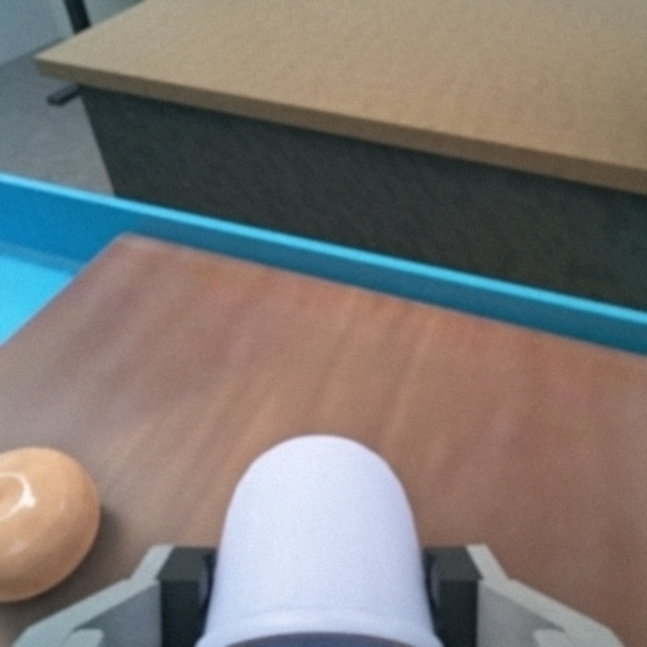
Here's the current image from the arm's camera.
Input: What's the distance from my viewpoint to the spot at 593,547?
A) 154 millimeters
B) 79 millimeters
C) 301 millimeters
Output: A
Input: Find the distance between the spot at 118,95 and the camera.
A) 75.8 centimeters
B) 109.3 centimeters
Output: A
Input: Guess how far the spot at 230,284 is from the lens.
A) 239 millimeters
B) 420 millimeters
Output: A
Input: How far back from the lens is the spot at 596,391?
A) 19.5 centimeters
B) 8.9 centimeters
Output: A
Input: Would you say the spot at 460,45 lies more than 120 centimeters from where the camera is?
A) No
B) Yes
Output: A
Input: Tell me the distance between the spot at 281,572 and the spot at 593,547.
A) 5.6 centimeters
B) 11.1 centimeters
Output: B
